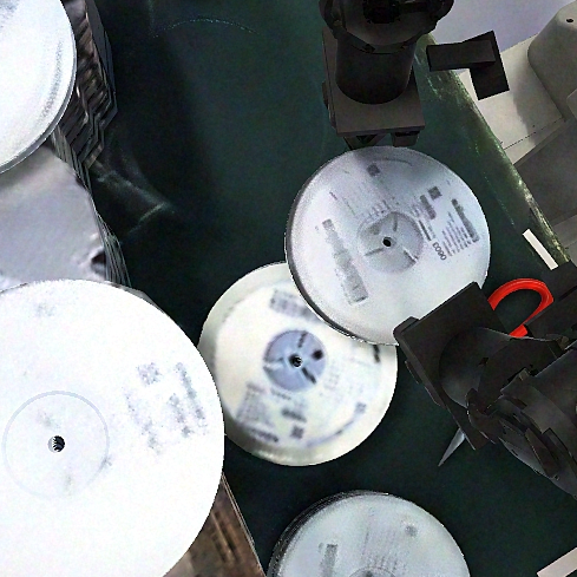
Q: Depth reading at the white rectangular strip at 564,562? Answer in a sentence.
A: The white rectangular strip at 564,562 is at a depth of 63.3 centimeters.
Q: What's the length of the vector from the white rectangular strip at 564,562 to the white reel at 425,277? Answer in a sentence.
A: distance from the white rectangular strip at 564,562 to the white reel at 425,277 is roughly 29.4 centimeters
Q: Which is more close to camera, the spot at pixel 460,2 or the white reel at 425,277? Answer in a sentence.
A: Of the spot at pixel 460,2 and the white reel at 425,277, the one in front from the camera's view is the white reel at 425,277.
Q: i need the depth for the spot at pixel 520,415
Answer in a sentence.
A: The distance between the lens and the spot at pixel 520,415 is 35.9 centimeters.
Q: Tell me the distance from the camera to the spot at pixel 54,241. Answer in a sentence.
A: The depth at the spot at pixel 54,241 is 46.2 centimeters.
Q: is the spot at pixel 117,379 nearer to camera compared to the spot at pixel 549,63
Yes or no?
A: Yes.
Q: What's the depth of the spot at pixel 461,535 in this frame? Answer in a sentence.
A: From the viewpoint of this photo, the spot at pixel 461,535 is 63.2 centimeters away.
Q: Find the depth of the spot at pixel 34,354. Answer in a sentence.
A: The spot at pixel 34,354 is at a depth of 37.0 centimeters.
